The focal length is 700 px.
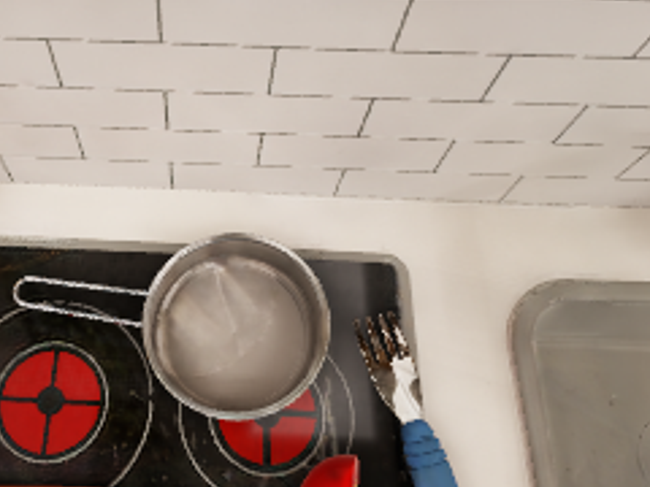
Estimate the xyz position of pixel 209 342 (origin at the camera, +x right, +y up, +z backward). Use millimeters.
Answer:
(-64, -54, -389)

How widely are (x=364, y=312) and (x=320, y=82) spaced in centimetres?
14.4

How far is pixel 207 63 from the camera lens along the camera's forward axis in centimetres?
30.2

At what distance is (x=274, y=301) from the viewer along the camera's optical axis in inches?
15.85

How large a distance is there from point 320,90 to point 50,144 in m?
0.153

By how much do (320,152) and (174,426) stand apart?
0.538 ft

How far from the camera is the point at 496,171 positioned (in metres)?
0.415

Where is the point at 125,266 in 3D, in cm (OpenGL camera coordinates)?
(-11.5, -1.4, -39.6)

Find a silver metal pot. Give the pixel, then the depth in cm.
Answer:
(258, 355), 39.1 cm

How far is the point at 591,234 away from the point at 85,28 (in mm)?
323

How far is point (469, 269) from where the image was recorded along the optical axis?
436mm

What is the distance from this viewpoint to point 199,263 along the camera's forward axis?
40.0 cm

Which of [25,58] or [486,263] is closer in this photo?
[25,58]

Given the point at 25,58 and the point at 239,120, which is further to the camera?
the point at 239,120

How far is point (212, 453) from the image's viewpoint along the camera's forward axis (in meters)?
0.370

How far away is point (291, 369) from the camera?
390 millimetres

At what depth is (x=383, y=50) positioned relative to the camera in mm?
301
